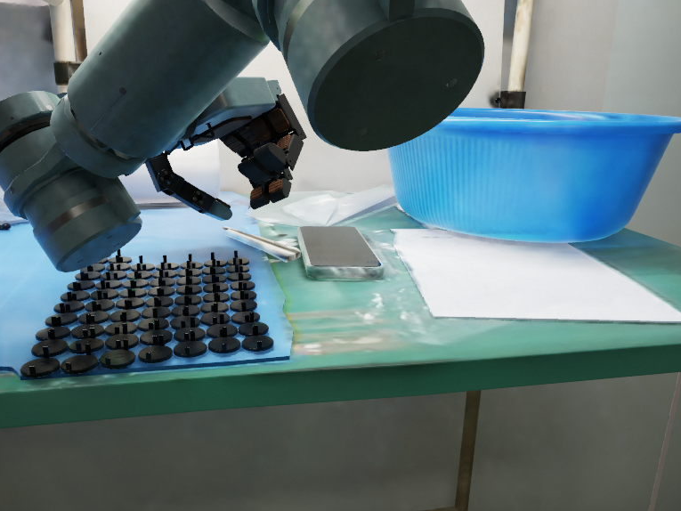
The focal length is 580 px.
How far does the camera sit from the blue plastic basin near (606,166)? In meters, please. Round it. Use a full sentence.
=> In camera coordinates, the blue plastic basin near (606,166) has a depth of 0.64 metres.
Is the black disc near (118,328) nearer to the camera than the mobile phone near (319,248), or the other way round? Use a full sentence.
=> Comparing how far the mobile phone near (319,248) and the black disc near (118,328) are from the camera, the nearer is the black disc.
Estimate the real-world distance between the mobile phone near (319,248) and the blue plastic basin near (606,166). In meters, please. Round it. Use a full sentence.
=> The segment joining the mobile phone near (319,248) and the blue plastic basin near (606,166) has a length of 0.33 metres.
Camera distance of the white paper sheet near (524,289)? In meters, please. Round it. Use a full sentence.
=> From where the picture was taken, the white paper sheet near (524,289) is about 0.54 metres away.
What's the z-distance of the spot at (153,272) from the camera? In meters, please. Round it. Use a full sentence.
=> From where the picture was taken, the spot at (153,272) is about 0.54 metres away.
Which is nearer to the camera, would you say: the spot at (631,139) or the spot at (162,205)? Use a full sentence.
=> Comparing the spot at (631,139) and the spot at (162,205), the smaller distance from the camera belongs to the spot at (631,139).
